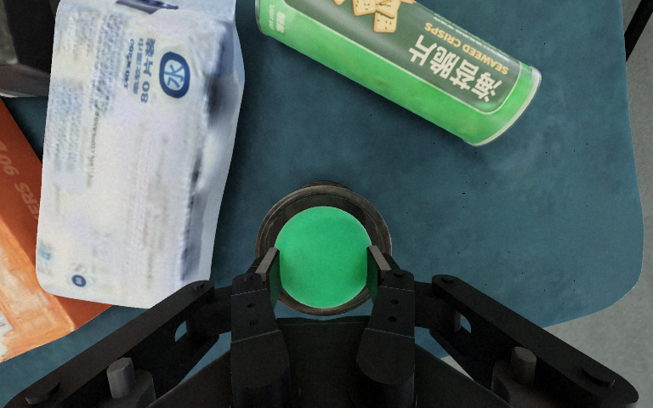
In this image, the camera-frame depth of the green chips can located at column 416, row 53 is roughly 17 cm.
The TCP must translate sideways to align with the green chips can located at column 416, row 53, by 6 cm right.
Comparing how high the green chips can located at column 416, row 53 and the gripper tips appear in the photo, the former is higher.
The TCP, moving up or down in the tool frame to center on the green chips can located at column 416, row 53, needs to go 13 cm up.
